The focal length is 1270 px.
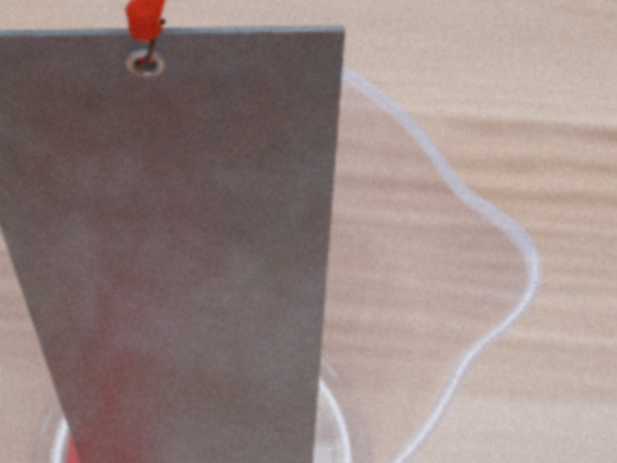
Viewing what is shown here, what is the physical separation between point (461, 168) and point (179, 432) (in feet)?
0.382

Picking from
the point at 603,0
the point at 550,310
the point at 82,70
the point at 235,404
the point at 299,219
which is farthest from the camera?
the point at 603,0

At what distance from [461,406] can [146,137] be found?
0.480 ft

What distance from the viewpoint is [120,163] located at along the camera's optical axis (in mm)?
154

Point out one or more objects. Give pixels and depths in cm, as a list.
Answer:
- grey metal plate (189, 195): 16.0 cm

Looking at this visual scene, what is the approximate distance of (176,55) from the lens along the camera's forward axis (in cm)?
13.7

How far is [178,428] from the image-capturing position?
0.729 ft

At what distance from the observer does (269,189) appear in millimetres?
160

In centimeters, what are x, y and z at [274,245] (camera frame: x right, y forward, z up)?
(-0.5, 17.1, -0.2)

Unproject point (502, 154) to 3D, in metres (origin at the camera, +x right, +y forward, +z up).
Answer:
(0.048, 0.312, 0.019)

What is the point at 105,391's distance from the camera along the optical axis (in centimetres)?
20.8

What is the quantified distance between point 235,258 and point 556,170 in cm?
15.5

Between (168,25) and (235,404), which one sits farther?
(168,25)

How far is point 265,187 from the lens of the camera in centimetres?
15.9

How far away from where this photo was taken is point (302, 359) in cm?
20.1

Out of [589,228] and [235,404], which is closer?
[235,404]

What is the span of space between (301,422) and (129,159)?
0.084 m

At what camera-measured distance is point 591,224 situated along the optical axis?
302 mm
